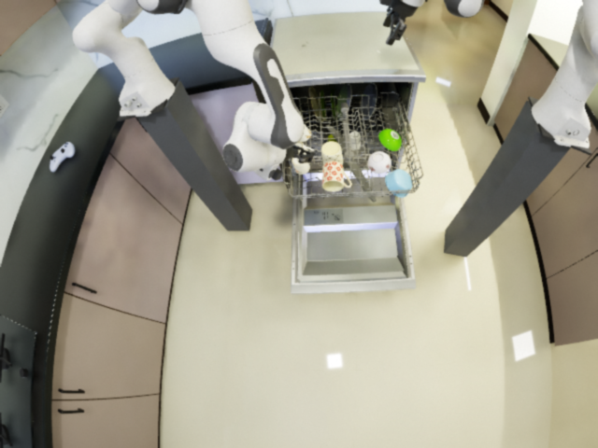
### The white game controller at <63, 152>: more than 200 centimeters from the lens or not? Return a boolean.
False

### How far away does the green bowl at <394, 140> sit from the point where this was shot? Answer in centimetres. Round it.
About 111 centimeters.

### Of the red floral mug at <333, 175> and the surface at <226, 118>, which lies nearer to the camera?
The red floral mug at <333, 175>.

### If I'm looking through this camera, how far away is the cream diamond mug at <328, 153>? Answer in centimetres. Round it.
About 108 centimeters.

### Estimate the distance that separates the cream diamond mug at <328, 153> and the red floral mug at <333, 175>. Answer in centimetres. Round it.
About 9 centimeters.

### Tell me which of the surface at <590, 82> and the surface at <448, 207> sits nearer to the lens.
The surface at <590, 82>.

